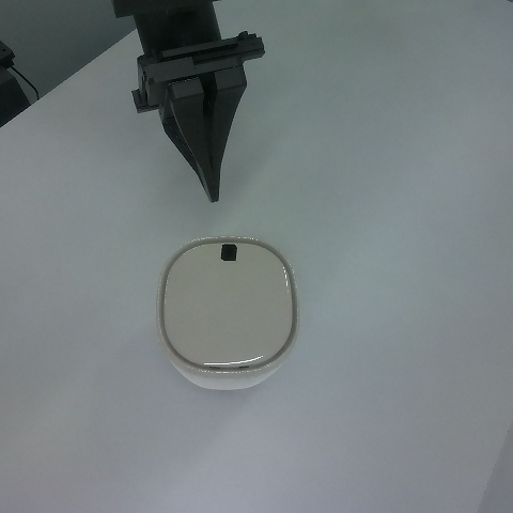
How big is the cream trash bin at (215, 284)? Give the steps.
Real size ≈ 14.7 cm
Opposite edges: (228, 236), (228, 390)
Size in pixels = 390 - 236 = 154 px
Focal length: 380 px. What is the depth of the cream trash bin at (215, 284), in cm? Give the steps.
Distance from the camera = focal length · real size / size in pixels = 380 · 14.7 / 154 = 36.3 cm
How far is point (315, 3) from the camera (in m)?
0.759
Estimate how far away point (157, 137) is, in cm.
60.0
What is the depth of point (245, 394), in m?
0.443
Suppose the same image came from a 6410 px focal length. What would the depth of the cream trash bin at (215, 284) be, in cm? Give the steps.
Distance from the camera = focal length · real size / size in pixels = 6410 · 14.7 / 154 = 611.9 cm
